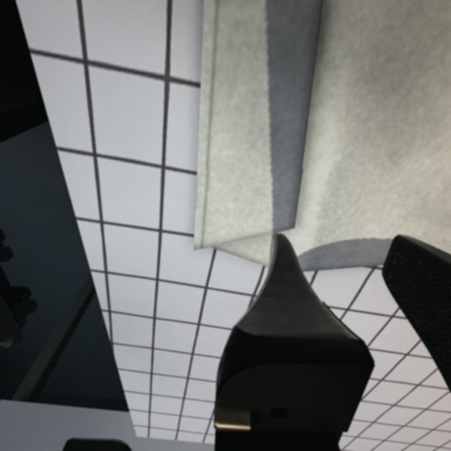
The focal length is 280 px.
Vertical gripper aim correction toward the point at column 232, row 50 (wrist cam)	Up.
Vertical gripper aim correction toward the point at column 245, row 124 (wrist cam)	Up.
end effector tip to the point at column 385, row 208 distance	8.0 cm.
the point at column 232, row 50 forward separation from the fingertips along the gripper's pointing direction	4.9 cm.
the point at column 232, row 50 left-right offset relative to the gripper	Left 4.4 cm.
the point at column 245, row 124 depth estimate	14.3 cm.
